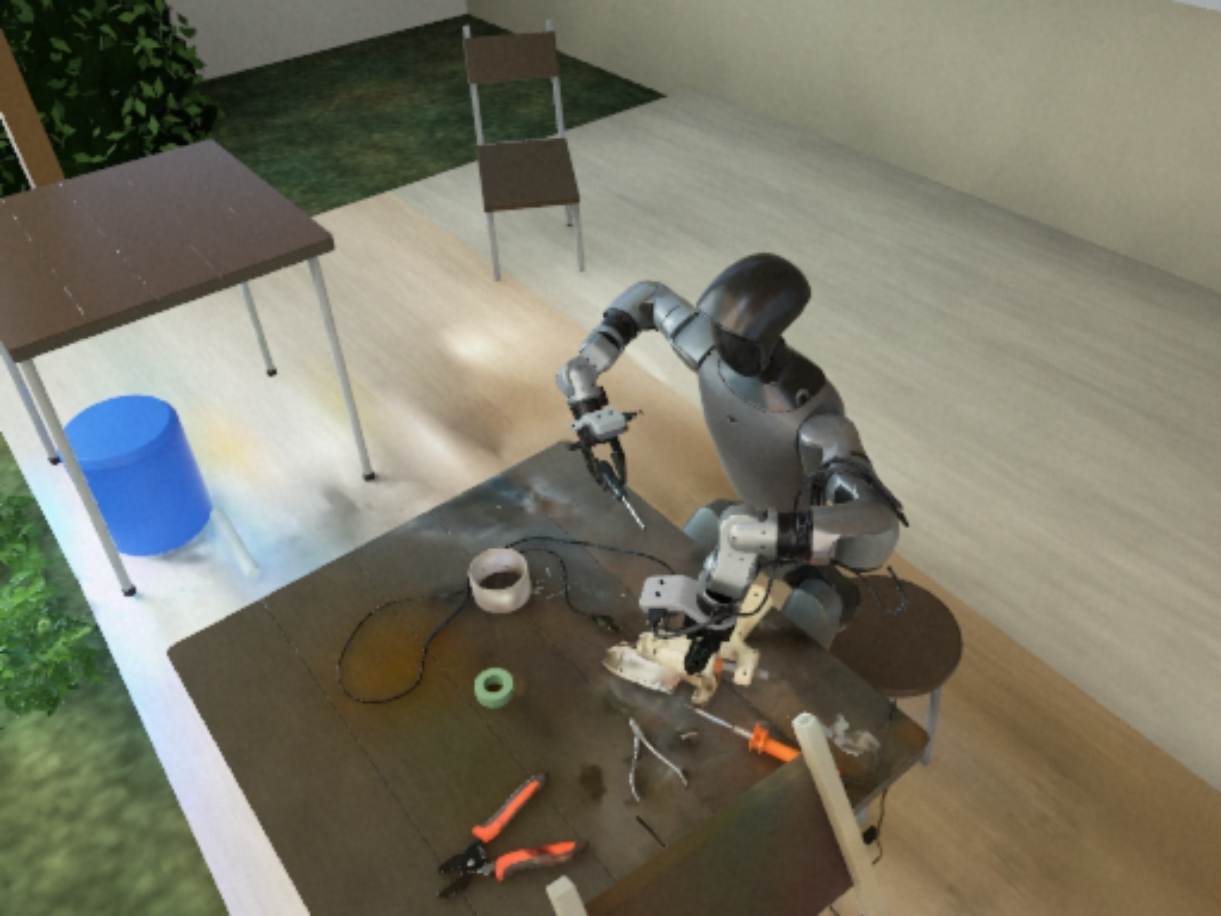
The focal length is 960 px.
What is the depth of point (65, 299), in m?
2.126
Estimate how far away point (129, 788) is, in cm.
221.3
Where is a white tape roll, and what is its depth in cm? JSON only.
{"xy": [478, 568], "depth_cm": 144.4}
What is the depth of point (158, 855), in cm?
209.0
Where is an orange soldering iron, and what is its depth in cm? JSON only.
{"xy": [788, 754], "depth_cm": 120.2}
